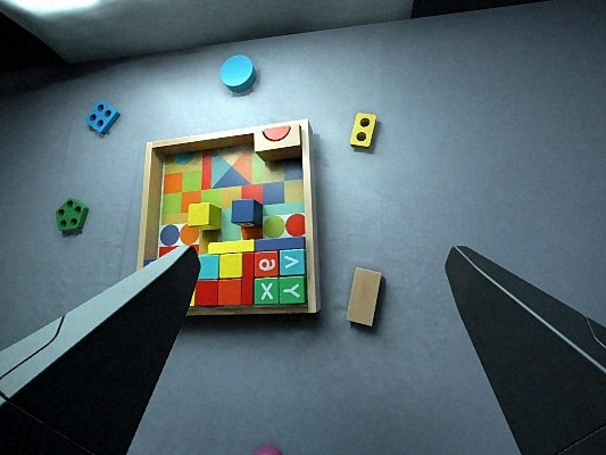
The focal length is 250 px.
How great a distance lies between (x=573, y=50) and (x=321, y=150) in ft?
1.064

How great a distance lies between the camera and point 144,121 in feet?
1.387

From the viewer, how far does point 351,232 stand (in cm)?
31.2

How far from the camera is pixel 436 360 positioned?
266 mm

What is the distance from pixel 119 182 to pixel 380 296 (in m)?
0.418

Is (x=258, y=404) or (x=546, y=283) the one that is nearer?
(x=546, y=283)

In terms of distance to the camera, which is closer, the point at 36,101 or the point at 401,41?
the point at 401,41

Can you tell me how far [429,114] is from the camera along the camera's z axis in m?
0.312

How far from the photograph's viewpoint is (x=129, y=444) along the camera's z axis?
65 millimetres

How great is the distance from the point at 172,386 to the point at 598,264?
1.671 ft

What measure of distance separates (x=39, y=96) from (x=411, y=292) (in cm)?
70.1

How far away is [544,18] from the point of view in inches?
11.64

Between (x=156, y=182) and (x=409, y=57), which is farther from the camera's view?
(x=156, y=182)

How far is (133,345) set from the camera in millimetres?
64

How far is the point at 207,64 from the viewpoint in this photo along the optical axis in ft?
1.351

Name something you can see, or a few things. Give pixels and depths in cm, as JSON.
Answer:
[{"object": "yellow bar", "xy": [229, 245], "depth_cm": 31.1}, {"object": "plain wooden block", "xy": [370, 283], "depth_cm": 28.3}, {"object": "red bar", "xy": [248, 269], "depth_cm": 29.9}, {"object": "green block", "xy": [298, 287], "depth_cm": 28.1}, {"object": "green pentagon", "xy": [73, 216], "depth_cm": 41.2}, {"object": "light blue disc", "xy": [235, 81], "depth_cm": 37.4}]

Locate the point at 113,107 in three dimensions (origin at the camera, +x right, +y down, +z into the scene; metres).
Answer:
(-0.309, -0.198, 0.444)

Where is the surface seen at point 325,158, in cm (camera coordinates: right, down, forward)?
(3.3, -9.2, 33.7)
